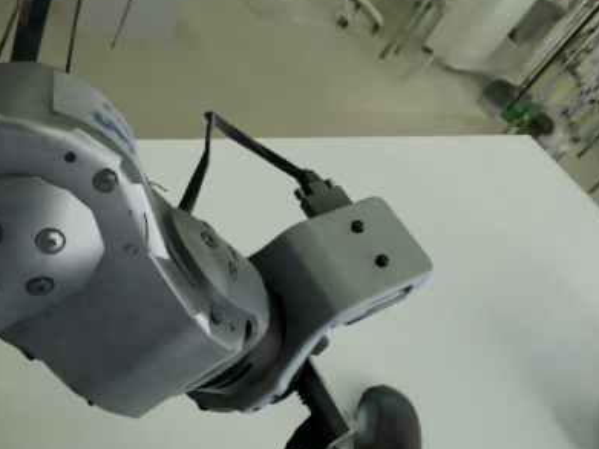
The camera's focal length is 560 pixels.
Prompt: Estimate how far point (434, 357) lies from point (431, 294) in the physical scene. Report lengths in metres.
Response: 0.10 m

Prompt: Quick one: depth of point (115, 376) in metres?
Response: 0.16 m

Prompt: quick check: point (538, 230) or point (431, 294) closer to cam?
Response: Point (431, 294)

